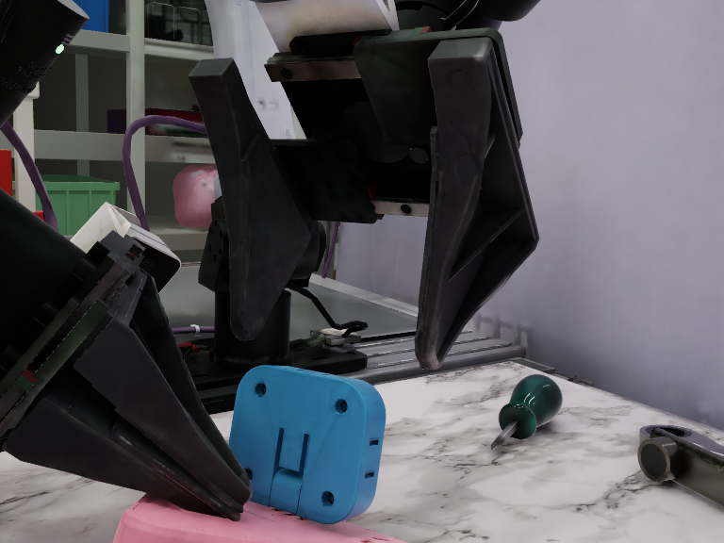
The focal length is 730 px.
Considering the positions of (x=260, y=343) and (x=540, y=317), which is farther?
(x=540, y=317)

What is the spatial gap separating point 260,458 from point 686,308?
439mm

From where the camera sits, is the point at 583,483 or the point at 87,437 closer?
the point at 87,437

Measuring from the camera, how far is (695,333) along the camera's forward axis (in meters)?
0.603

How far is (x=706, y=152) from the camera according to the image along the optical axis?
0.593m

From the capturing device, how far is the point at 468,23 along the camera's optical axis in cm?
35.0

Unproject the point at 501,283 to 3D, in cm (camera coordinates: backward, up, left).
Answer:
(-30.9, -0.5, -5.9)

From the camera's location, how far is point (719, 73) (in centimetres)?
58.3

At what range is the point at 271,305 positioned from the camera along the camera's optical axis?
0.350m

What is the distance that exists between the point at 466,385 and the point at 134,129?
327mm

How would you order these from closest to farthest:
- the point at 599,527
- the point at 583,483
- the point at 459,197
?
the point at 459,197 < the point at 599,527 < the point at 583,483

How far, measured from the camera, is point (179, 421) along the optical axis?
0.250m

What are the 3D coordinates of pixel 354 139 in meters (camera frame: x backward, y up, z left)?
(-0.342, 0.061, 0.003)

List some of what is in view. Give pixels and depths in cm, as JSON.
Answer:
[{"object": "blue plug", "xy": [333, 437], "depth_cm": 28.8}, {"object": "green screwdriver", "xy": [526, 402], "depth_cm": 50.0}]

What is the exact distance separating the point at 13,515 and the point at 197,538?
190mm

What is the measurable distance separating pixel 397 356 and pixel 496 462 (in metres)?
0.243

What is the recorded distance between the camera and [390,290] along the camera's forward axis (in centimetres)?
93.4

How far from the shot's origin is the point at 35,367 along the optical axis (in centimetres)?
24.4
